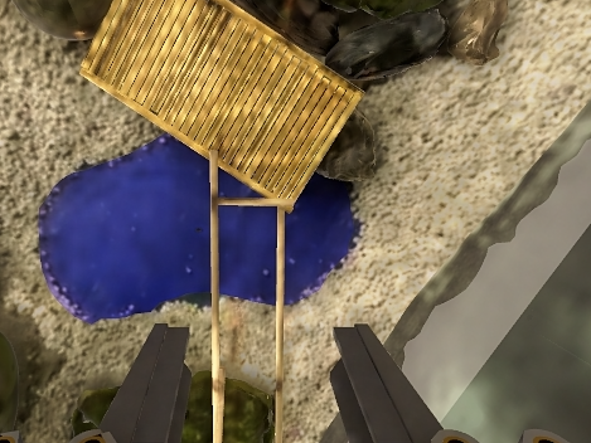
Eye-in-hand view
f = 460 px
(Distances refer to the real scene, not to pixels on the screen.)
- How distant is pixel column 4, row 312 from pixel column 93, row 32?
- Around 148 millimeters.
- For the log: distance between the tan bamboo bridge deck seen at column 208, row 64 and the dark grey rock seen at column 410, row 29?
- Looks like 82 millimeters.
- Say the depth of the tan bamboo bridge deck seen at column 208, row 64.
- Roughly 174 millimeters from the viewpoint.
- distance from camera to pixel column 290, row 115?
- 182 millimeters, roughly.
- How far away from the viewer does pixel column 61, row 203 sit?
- It's about 219 millimeters away.
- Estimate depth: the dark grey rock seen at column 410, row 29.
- Roughly 193 millimeters.
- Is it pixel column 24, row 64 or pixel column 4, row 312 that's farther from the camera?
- pixel column 4, row 312
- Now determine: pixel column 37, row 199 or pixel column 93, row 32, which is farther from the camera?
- Pixel column 37, row 199 sits farther back.
